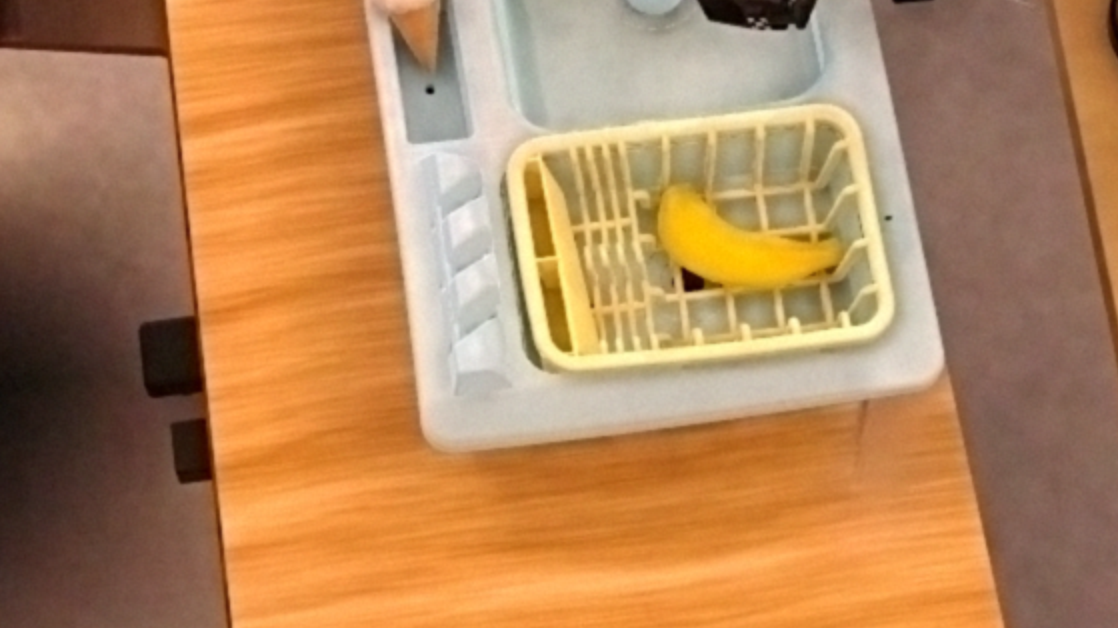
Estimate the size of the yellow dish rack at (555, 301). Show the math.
True size ≈ 18.6 cm
Edge pixels: (518, 262), (877, 219)
Size in the image = √((877 − 518)² + (262 − 219)²) = 362 px
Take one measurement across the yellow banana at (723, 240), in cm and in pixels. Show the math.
True size ≈ 8.5 cm
Edge pixels: (658, 217), (811, 273)
Size in the image = √((811 − 658)² + (273 − 217)²) = 163 px
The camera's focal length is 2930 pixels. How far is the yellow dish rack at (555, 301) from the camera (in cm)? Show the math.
Distance = focal length × true size / size in the image = 2930 × 18.6 / 362 = 150.5 cm
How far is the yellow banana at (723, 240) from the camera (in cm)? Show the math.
Distance = focal length × true size / size in the image = 2930 × 8.5 / 163 = 152.8 cm
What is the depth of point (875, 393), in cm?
148.3
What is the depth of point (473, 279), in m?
1.483
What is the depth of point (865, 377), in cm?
148.3
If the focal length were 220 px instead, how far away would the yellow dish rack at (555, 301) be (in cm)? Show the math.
Distance = focal length × true size / size in the image = 220 × 18.6 / 362 = 11.3 cm
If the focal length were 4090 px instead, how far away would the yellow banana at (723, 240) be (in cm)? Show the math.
Distance = focal length × true size / size in the image = 4090 × 8.5 / 163 = 213.3 cm
